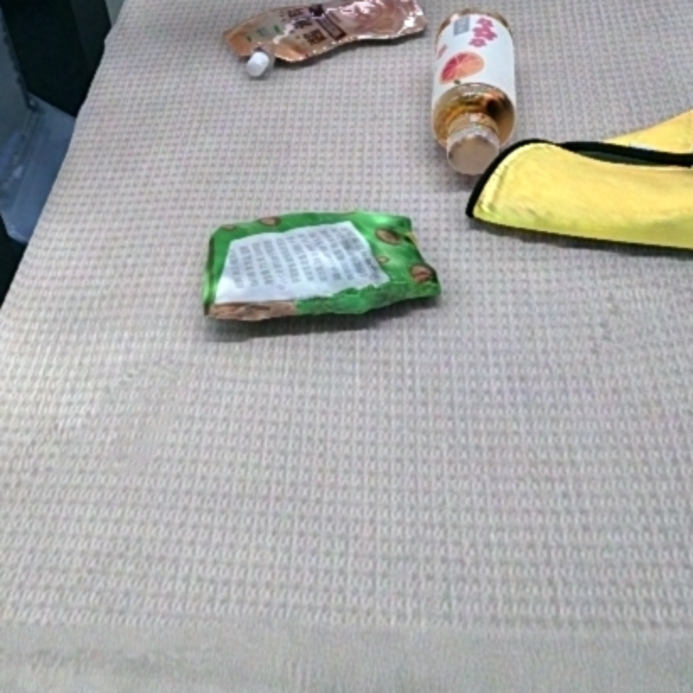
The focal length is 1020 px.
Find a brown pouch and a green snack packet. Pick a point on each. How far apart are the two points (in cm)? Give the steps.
Brown pouch: pixel (302, 24), depth ~ 100.0 cm
Green snack packet: pixel (370, 255), depth ~ 71.8 cm
Gap across the image ~ 22.4 cm
Depth gap = 100.0 - 71.8 = 28.2 cm
Total distance = sqrt(gap across the image**2 + depth gap**2) = sqrt(22.4**2 + 28.2**2) = 36.0 cm
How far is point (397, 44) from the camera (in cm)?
98.5
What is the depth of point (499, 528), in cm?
57.9
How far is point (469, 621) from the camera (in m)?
0.54
